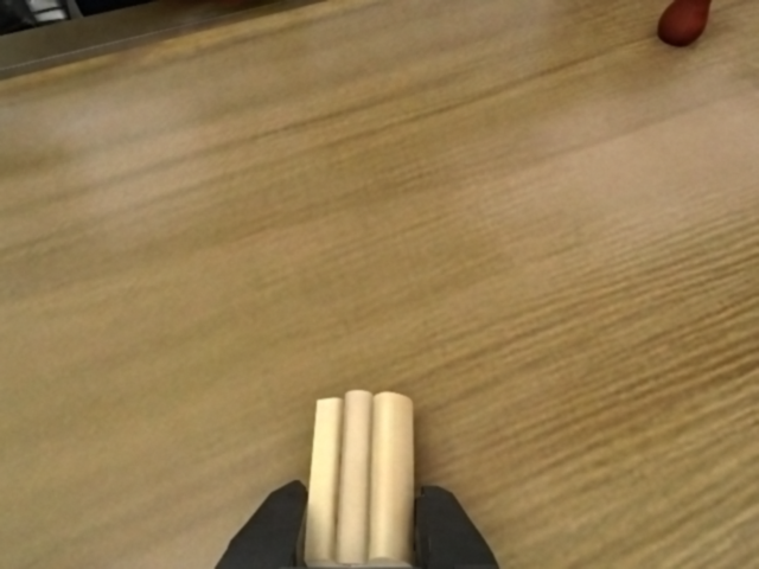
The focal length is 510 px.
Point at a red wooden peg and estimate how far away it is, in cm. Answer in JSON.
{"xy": [689, 21], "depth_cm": 28.5}
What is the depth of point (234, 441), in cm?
18.4
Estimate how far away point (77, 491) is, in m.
0.175
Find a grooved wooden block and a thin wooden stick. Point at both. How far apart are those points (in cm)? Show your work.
Grooved wooden block: at (396, 459), depth ≈ 15.0 cm
Thin wooden stick: at (358, 410), depth ≈ 15.5 cm
Offset in the image plane ≈ 1.7 cm
Depth offset = 15.5 - 15.0 = 0.5 cm
Distance = √(offset in the image plane² + depth offset²) = √(1.7² + 0.5²) = 1.8 cm
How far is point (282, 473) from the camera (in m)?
0.178
